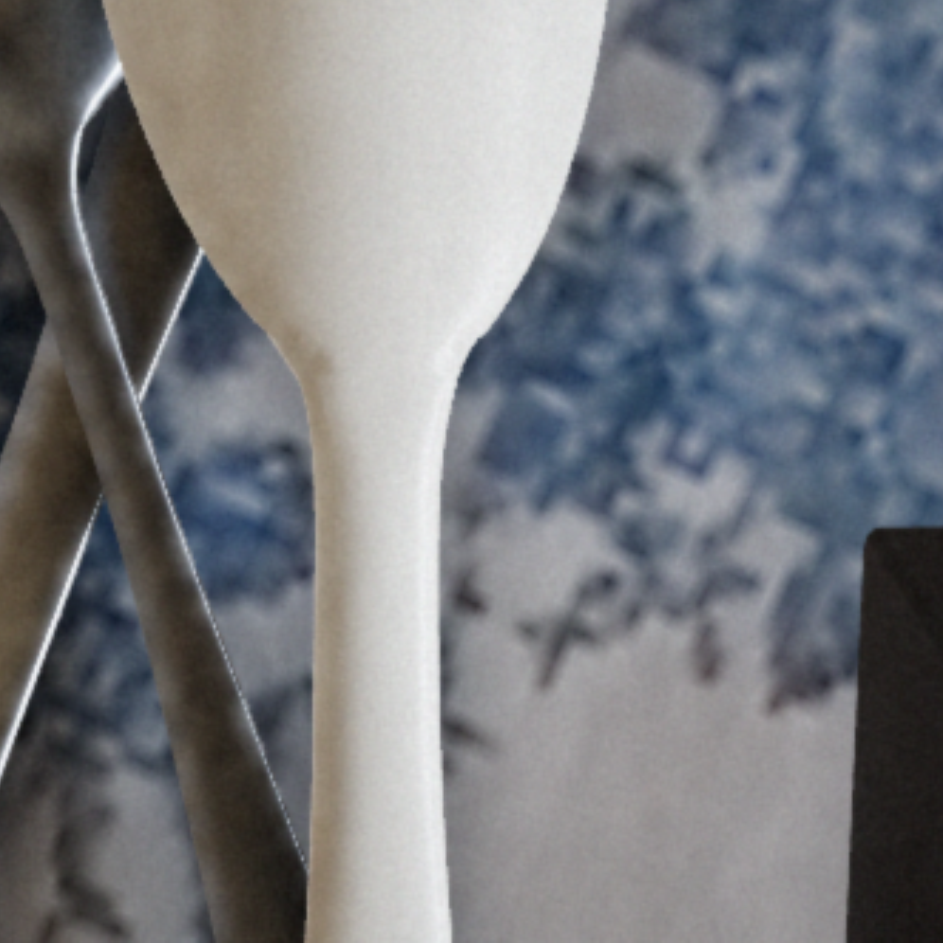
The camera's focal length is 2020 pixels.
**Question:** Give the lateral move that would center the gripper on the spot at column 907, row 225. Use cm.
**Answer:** Right by 3.5 cm.

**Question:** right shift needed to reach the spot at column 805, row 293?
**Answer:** Yes.

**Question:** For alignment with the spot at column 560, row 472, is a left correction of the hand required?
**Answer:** No.

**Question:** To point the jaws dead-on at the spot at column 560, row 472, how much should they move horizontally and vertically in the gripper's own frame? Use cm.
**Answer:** Right by 1.1 cm and down by 1.1 cm.

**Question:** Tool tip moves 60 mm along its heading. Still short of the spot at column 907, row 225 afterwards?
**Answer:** Yes.

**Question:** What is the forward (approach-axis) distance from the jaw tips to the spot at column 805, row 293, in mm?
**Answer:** 82 mm.

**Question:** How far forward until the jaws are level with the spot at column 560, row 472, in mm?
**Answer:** 78 mm.

